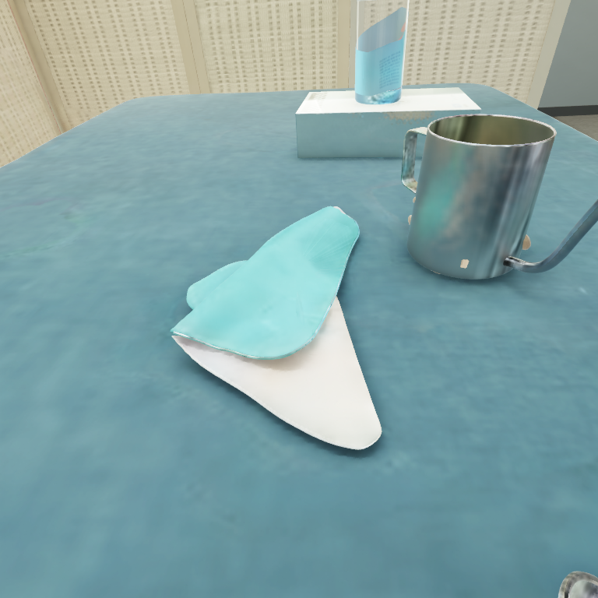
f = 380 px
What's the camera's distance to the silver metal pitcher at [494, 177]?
Roughly 19.0 cm from the viewpoint.
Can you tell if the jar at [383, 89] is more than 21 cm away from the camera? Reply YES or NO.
YES.
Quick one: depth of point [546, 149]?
About 18.8 cm from the camera.
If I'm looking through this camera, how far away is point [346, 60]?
Its depth is about 99.4 cm.
